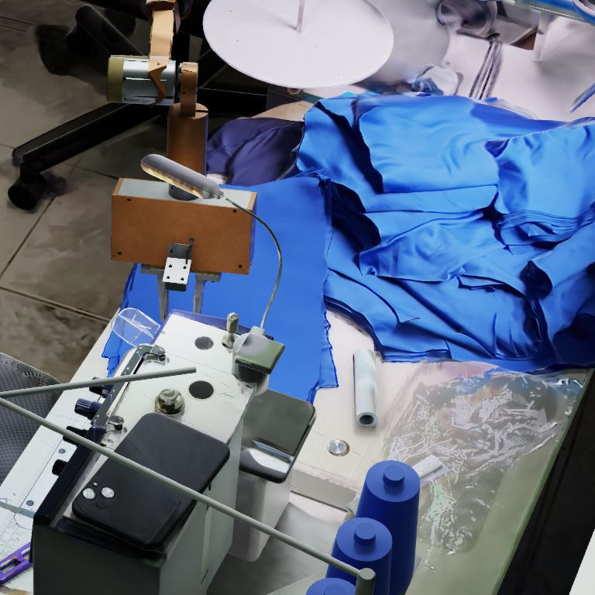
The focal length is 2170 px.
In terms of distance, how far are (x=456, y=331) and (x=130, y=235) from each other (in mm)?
434

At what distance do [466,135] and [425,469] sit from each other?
0.522 meters

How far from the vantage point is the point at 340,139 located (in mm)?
2708

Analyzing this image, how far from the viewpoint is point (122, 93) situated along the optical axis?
2.308 m

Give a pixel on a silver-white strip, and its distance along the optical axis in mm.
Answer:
[431,462], 2436 mm

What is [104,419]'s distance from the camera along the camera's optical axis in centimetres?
211.5

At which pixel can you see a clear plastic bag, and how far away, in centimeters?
(453, 428), 248.4 centimeters

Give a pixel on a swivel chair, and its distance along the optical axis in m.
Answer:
(31,189), 3.822 m

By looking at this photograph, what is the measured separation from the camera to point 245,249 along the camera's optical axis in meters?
2.395

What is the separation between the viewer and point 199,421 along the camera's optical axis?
2.133m

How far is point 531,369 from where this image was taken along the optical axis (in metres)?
2.561

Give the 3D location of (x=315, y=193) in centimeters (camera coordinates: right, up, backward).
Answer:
(2.2, 12.8, -266.8)

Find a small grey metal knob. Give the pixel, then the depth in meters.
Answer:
(230, 340), 2.207 meters

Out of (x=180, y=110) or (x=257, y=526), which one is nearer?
(x=257, y=526)

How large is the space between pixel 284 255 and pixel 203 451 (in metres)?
0.594

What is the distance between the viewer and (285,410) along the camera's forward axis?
2.350m

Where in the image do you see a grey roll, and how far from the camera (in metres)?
(362,419), 2.487 metres

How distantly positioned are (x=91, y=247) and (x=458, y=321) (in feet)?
4.369

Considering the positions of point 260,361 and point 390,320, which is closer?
point 260,361

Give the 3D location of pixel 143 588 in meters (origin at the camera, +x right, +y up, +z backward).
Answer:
(-0.144, -0.272, -2.028)

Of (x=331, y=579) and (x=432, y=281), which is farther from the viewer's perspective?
(x=432, y=281)

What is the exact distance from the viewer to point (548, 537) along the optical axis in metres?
3.412
